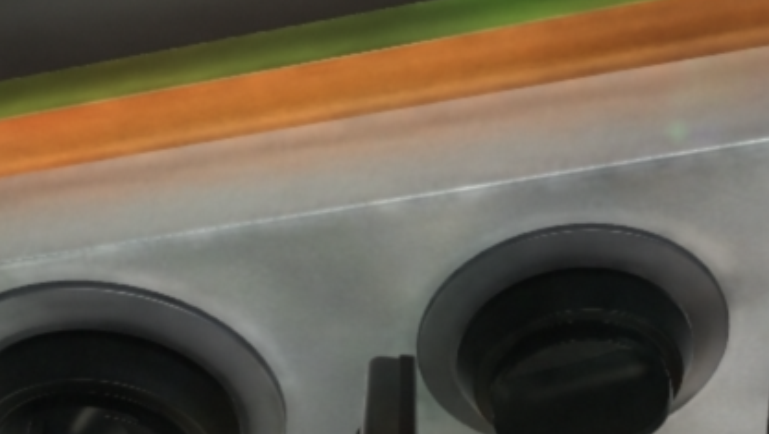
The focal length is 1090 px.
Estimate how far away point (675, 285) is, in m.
0.168
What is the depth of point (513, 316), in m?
0.165
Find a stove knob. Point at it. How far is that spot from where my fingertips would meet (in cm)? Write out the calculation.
Where the fingertips would meet: at (589, 397), depth ~ 17.2 cm
Stove knob: at (556, 381), depth ~ 16.7 cm
Ahead = object depth - fingertip depth = 16.7 - 17.2 = -0.5 cm
Right of the fingertips ~ -0.6 cm
Down from the fingertips ~ -0.3 cm
Distance = sqrt(ahead**2 + right**2 + down**2) = sqrt((-0.5)**2 + (-0.6)**2 + (-0.3)**2) = 0.8 cm
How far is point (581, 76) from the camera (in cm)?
16.1
